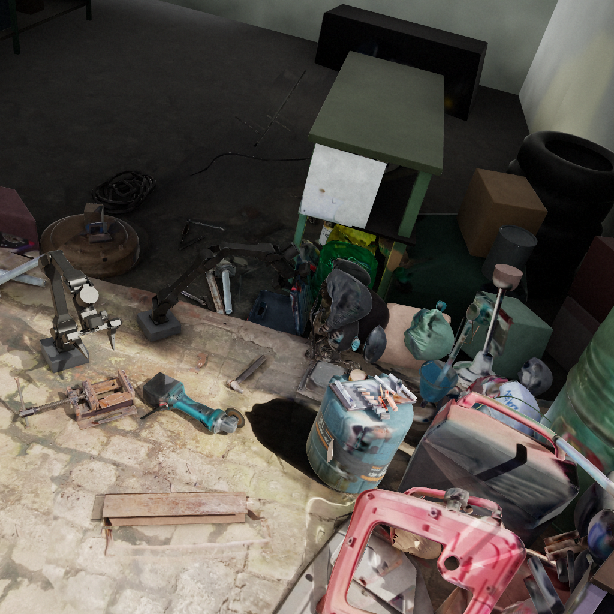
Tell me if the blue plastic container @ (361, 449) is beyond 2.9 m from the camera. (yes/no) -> No
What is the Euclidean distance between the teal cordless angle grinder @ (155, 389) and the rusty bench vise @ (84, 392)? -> 0.25 m or so.
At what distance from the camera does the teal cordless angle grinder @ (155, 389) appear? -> I'd estimate 2.25 m.
